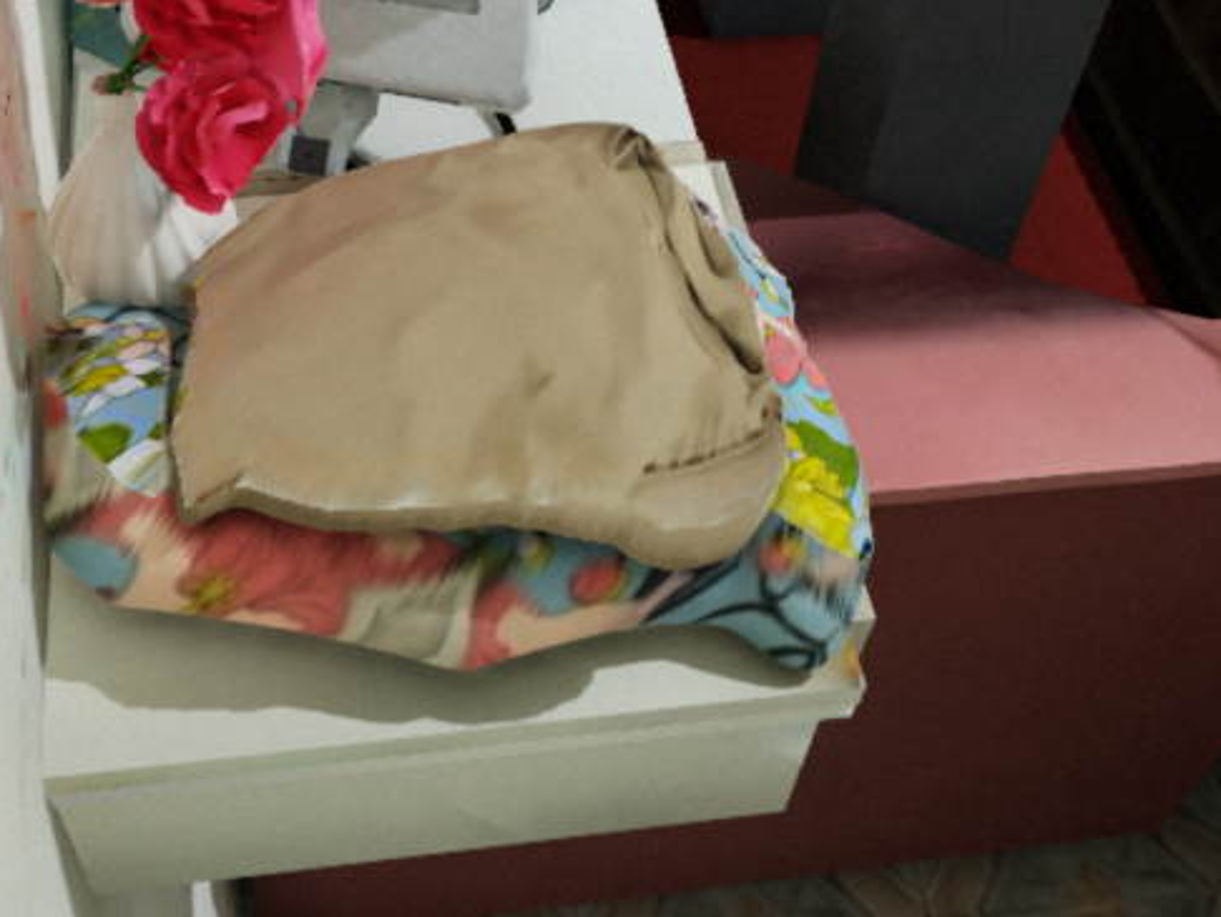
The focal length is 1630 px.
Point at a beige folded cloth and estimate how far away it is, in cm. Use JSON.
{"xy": [511, 403], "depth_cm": 62.9}
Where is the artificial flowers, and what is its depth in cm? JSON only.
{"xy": [227, 69], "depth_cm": 61.0}
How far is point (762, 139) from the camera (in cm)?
153.5
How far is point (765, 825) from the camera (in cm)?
147.2
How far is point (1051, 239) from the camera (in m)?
1.475
